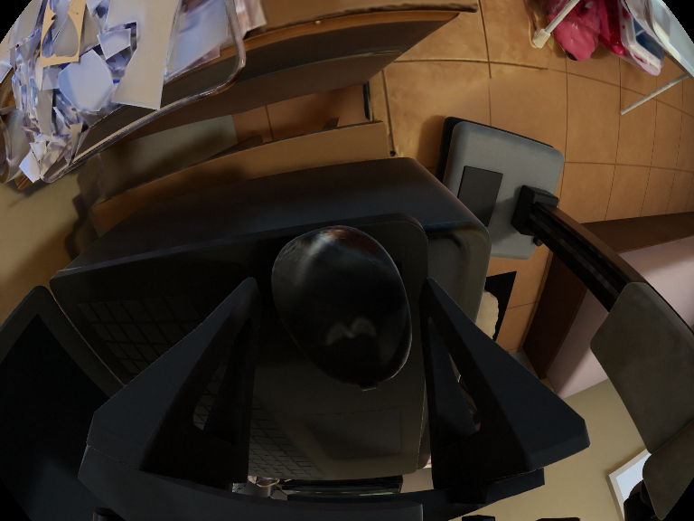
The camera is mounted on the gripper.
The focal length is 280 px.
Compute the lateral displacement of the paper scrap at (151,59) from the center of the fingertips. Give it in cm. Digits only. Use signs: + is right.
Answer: -7.5
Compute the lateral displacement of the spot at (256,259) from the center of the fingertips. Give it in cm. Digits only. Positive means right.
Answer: -3.5
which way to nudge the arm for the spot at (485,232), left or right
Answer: right
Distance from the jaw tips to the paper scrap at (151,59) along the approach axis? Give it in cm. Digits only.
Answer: 3.8
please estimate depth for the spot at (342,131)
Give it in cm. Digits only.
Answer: 24.7
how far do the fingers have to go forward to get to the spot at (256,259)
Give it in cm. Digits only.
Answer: 1.1
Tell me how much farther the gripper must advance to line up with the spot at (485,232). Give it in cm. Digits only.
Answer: 3.5
